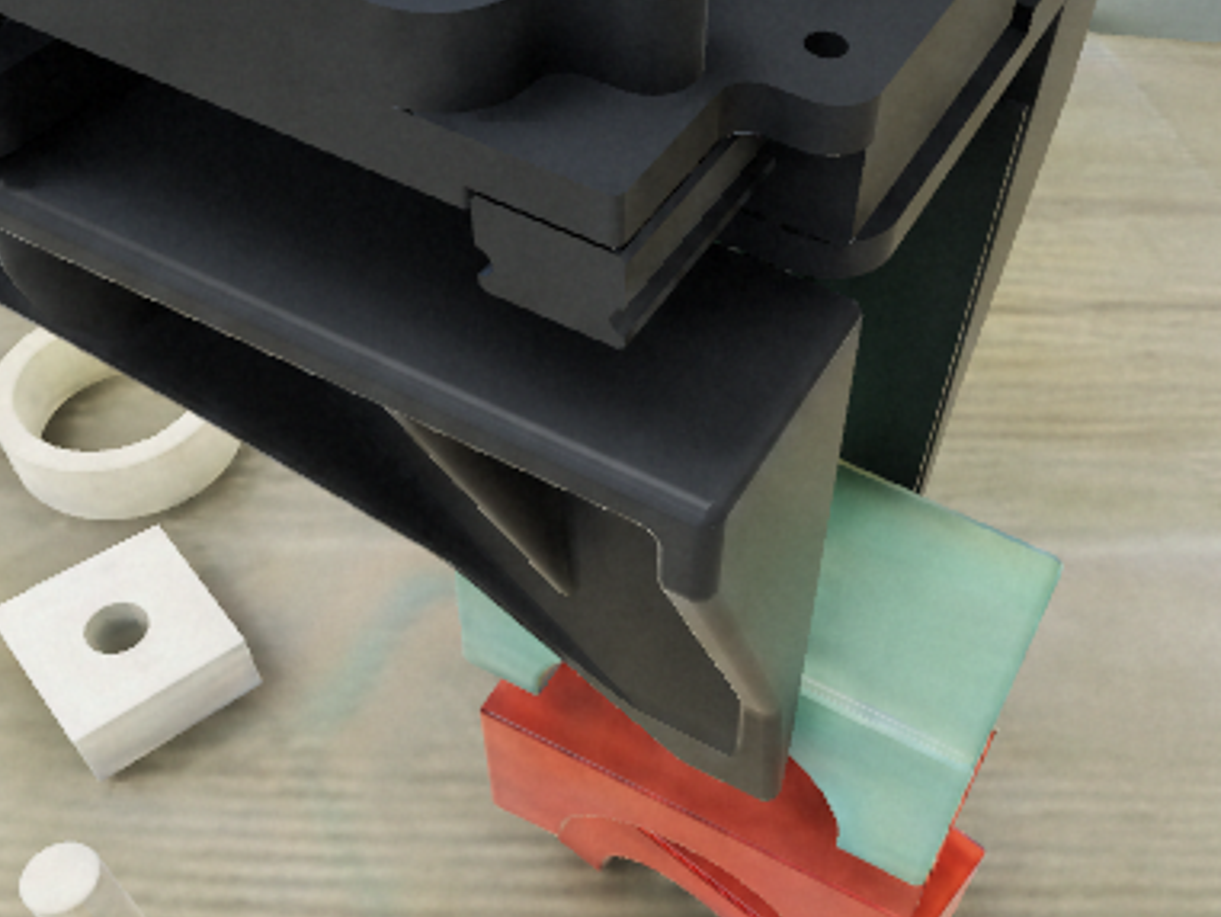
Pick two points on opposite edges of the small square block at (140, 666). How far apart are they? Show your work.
Actual size ≈ 3.3 cm
Endpoints: (78, 564), (182, 734)
Size in pixels = √((182 − 78)² + (734 − 564)²) = 199 px
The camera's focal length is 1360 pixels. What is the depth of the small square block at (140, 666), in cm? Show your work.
Distance from the camera = focal length × actual size / size in pixels = 1360 × 3.3 / 199 = 22.6 cm
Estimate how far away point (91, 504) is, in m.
0.243
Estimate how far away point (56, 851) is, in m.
0.163
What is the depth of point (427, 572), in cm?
24.9
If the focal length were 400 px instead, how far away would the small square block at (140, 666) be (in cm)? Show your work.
Distance from the camera = focal length × actual size / size in pixels = 400 × 3.3 / 199 = 6.6 cm
